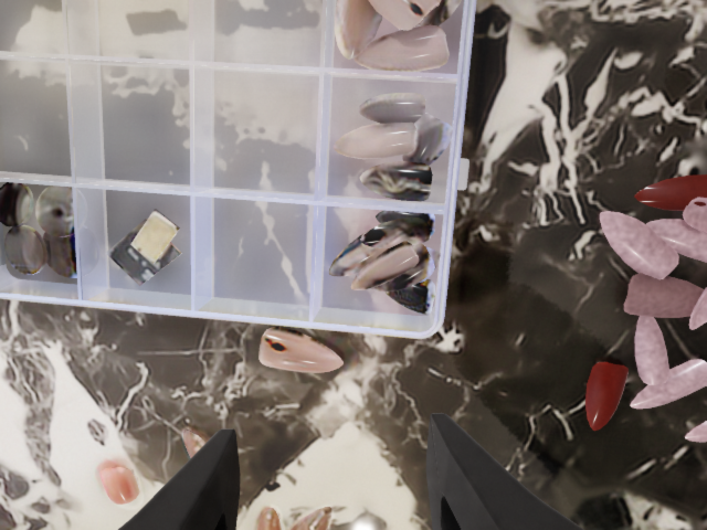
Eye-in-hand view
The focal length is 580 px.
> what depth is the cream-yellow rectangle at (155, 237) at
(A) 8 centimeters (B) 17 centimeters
B
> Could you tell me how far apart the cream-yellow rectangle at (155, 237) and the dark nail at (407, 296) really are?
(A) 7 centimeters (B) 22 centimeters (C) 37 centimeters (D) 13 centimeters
A
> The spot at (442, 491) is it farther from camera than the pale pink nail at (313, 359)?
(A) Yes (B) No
B
